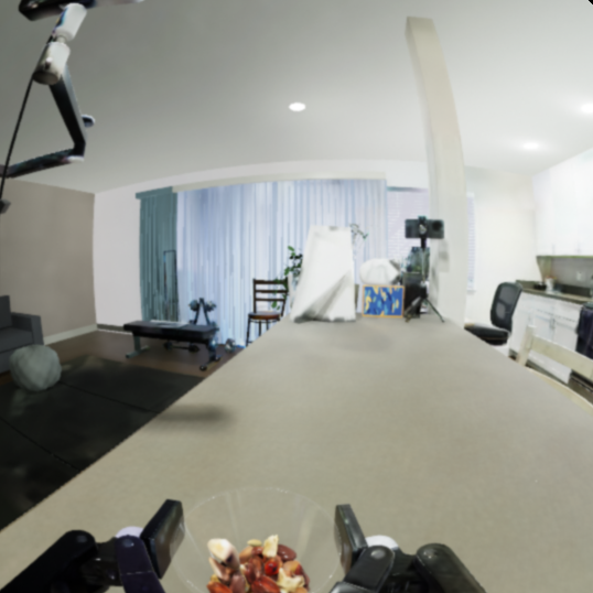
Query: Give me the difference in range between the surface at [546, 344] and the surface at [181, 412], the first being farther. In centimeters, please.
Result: ~28 cm
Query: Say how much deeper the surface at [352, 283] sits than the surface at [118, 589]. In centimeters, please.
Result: ~88 cm
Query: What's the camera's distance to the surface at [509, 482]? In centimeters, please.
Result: ~20 cm
